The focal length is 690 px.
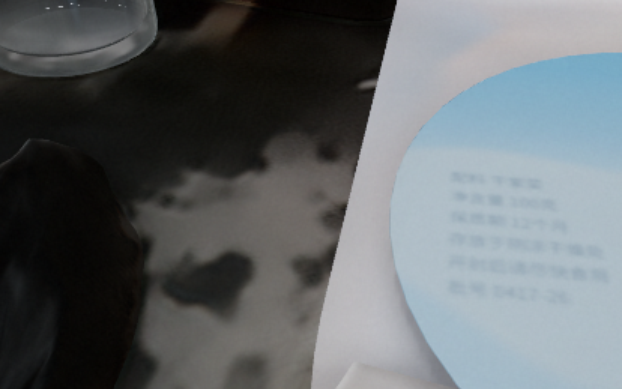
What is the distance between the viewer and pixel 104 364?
180 mm

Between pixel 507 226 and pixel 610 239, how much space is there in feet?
0.073

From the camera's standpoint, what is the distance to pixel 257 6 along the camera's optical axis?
1.163 feet

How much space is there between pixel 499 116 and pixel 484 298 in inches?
2.42

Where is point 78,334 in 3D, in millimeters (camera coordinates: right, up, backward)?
(-56, -35, -176)

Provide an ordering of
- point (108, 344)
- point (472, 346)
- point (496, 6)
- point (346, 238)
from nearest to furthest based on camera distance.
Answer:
point (472, 346) → point (346, 238) → point (108, 344) → point (496, 6)

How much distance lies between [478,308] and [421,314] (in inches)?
0.44

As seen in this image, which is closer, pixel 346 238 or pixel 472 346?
pixel 472 346

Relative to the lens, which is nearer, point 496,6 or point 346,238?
point 346,238

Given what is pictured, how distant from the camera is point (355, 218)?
6.32 inches

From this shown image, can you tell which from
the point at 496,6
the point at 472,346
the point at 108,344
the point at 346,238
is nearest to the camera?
the point at 472,346

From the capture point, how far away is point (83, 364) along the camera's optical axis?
174 mm

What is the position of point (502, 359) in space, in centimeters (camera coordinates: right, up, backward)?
(3.4, -3.0, -11.9)

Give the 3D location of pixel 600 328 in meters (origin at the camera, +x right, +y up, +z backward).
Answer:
(0.054, -0.025, -0.123)

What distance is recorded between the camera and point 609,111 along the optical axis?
0.174 m

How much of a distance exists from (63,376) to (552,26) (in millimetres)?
170

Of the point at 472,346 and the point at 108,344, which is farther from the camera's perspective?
the point at 108,344

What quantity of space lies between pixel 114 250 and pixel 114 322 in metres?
0.024

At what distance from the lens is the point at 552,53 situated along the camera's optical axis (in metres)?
0.202

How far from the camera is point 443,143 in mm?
166

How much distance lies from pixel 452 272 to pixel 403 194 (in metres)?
0.025

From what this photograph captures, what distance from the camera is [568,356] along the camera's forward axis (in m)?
0.119

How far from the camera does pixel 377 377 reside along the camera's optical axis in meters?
0.133
